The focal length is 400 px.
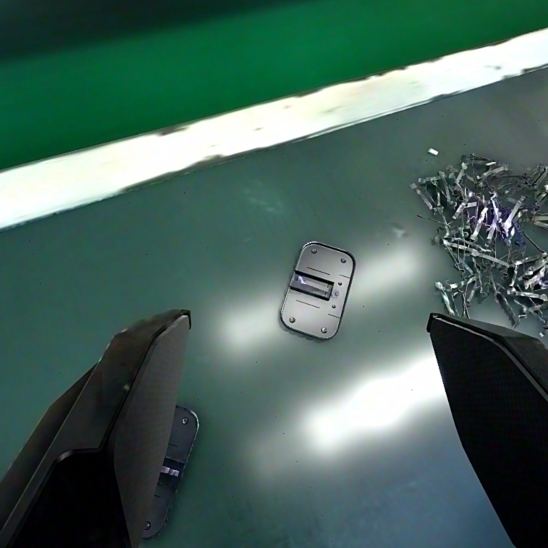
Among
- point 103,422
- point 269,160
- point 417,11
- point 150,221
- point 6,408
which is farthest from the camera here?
point 417,11

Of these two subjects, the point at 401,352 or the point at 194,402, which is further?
the point at 401,352

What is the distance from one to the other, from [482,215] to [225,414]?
0.771ft

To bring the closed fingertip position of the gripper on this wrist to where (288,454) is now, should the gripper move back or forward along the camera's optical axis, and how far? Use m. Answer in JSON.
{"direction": "forward", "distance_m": 0.127}

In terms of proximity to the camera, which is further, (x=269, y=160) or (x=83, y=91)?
(x=83, y=91)

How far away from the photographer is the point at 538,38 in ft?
1.344

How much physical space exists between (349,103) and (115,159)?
0.203 meters

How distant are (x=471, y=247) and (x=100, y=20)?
1.294ft

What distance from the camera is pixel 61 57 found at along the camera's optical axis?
36.1 centimetres

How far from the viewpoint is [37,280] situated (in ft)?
0.882

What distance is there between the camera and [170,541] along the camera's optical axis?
0.700ft

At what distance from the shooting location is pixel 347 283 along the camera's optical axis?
28.1cm

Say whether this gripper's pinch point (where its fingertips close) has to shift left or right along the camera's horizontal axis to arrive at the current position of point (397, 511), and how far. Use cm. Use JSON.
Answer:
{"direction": "right", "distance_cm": 5.9}

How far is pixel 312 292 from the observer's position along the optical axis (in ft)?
0.890

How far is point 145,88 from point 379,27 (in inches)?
9.58

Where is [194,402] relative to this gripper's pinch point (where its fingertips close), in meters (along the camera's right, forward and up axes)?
(-0.059, 0.136, -0.066)

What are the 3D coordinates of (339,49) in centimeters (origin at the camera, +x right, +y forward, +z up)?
(6.3, 39.1, 21.8)

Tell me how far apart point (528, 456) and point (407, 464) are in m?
0.193

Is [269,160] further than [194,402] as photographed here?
Yes

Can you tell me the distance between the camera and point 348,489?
0.230m

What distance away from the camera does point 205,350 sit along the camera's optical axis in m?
0.257

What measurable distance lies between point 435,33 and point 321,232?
0.276 metres

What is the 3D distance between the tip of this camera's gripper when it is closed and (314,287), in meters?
0.171

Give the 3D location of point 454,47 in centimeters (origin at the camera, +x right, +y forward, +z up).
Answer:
(18.2, 40.4, 22.8)

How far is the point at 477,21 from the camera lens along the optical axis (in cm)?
42.4

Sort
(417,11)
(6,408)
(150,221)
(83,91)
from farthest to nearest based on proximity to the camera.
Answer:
(417,11) > (83,91) > (150,221) > (6,408)

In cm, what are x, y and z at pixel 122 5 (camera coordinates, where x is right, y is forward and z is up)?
(-14.9, 39.6, 26.4)
